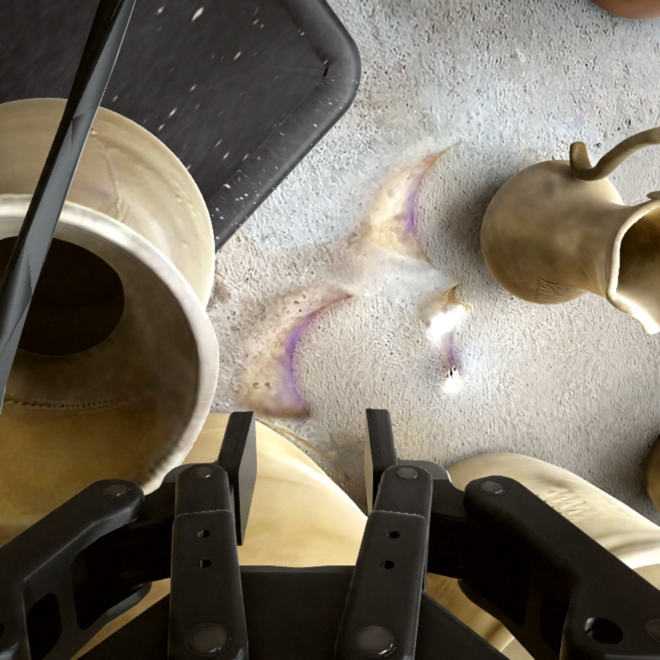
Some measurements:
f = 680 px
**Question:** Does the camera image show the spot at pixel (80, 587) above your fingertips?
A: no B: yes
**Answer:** A

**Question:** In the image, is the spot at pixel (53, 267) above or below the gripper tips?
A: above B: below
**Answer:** A

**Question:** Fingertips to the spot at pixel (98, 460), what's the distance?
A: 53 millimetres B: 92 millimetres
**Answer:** B

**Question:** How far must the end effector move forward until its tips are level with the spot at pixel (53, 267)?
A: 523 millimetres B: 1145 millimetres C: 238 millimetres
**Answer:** C

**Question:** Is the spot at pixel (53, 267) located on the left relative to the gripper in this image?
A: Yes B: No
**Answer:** A

